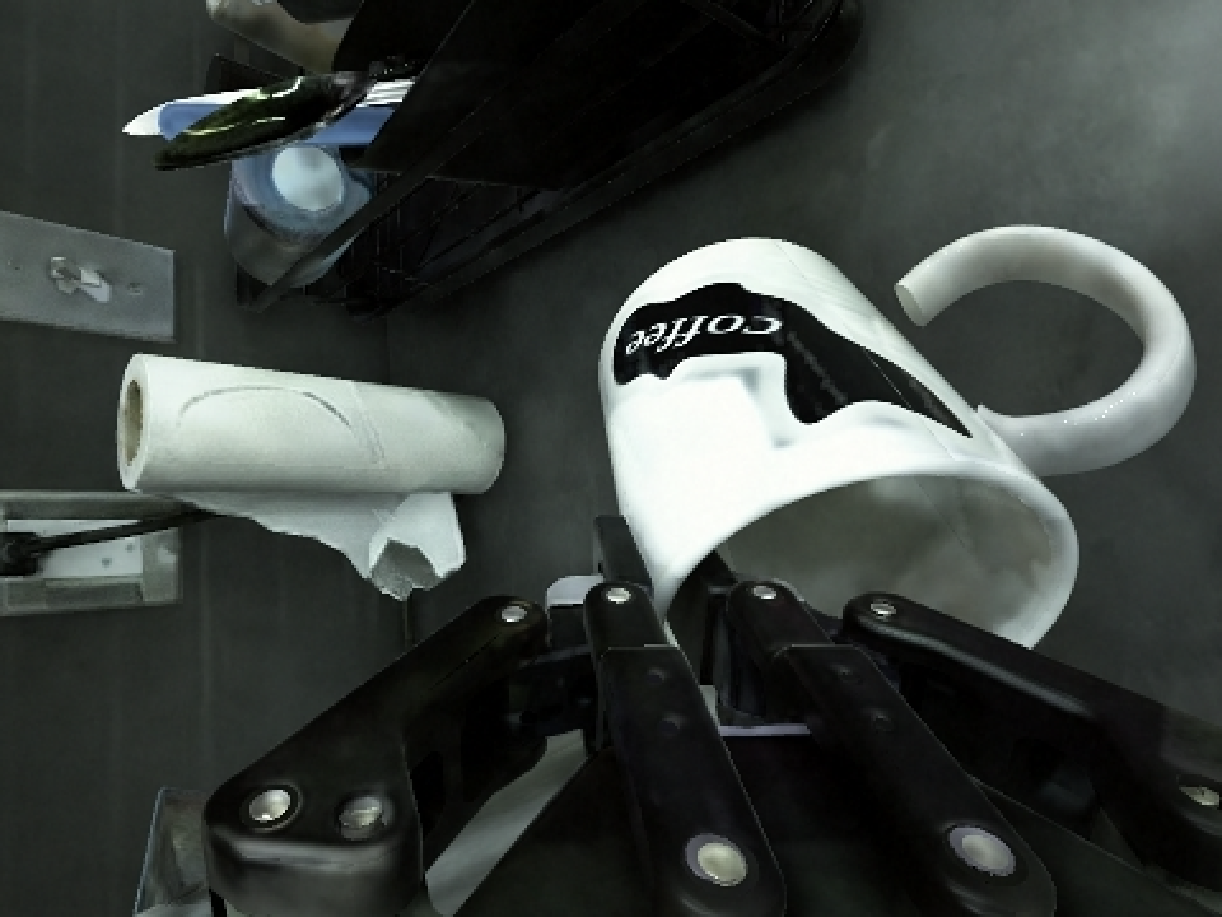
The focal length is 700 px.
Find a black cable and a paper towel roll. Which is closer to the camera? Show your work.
Black cable: pixel (34, 546), depth ≈ 33.5 cm
Paper towel roll: pixel (362, 436), depth ≈ 38.1 cm
Compare the depths: 33.5 < 38.1
Answer: black cable
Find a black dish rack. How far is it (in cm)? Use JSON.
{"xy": [574, 44], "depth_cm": 23.6}
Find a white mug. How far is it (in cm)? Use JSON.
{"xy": [775, 444], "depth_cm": 13.0}
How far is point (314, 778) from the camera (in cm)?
7.8
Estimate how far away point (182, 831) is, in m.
0.175
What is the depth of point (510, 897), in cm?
6.8
